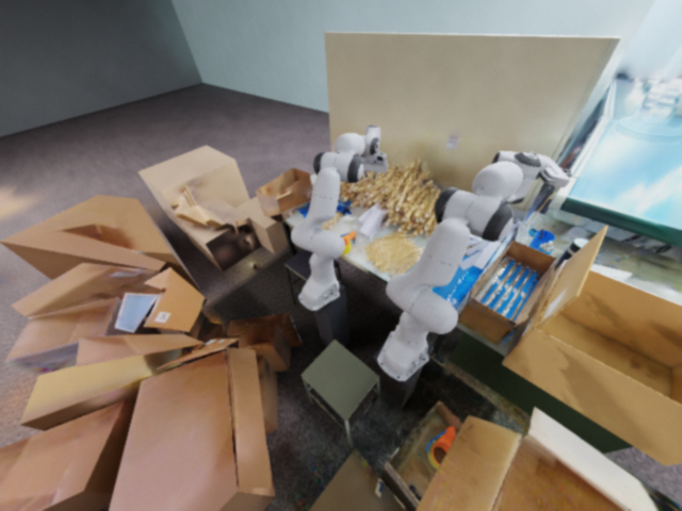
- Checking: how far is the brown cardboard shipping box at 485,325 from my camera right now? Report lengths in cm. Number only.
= 100.2
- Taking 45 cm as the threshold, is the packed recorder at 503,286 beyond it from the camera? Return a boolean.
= True
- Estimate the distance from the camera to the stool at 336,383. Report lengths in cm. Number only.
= 118.6
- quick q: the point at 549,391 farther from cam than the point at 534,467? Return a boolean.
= True
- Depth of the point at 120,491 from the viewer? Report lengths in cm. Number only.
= 93.2
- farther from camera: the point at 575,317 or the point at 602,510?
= point at 575,317
